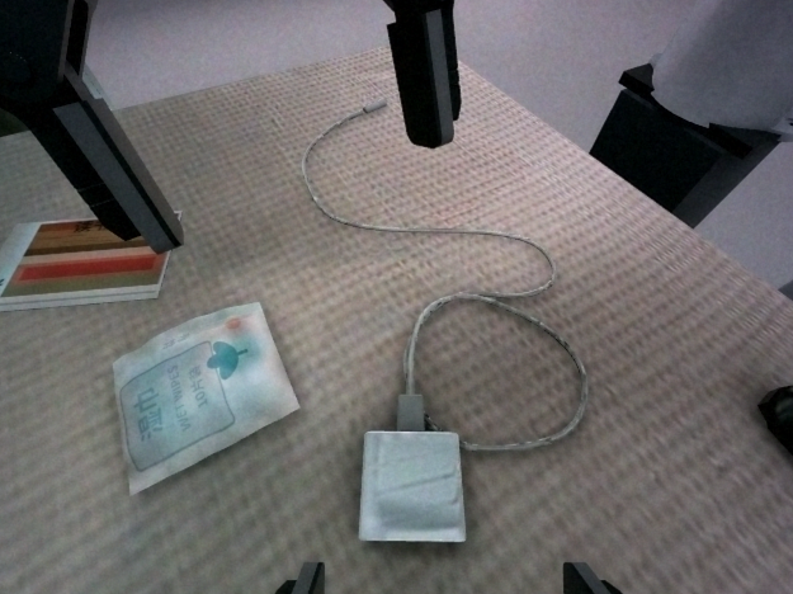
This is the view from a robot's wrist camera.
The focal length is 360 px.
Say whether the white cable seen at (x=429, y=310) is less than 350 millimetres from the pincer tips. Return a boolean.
true

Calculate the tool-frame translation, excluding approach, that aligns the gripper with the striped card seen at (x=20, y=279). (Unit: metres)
left by 0.310 / up by 0.129

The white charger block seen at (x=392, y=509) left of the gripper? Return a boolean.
true

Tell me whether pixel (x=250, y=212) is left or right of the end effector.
left

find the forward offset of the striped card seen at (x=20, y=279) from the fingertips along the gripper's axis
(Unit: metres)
0.136

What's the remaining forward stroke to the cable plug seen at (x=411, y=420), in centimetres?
7.2

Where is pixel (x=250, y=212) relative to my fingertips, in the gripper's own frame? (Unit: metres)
left by 0.149 / up by 0.194 / forward by 0.173

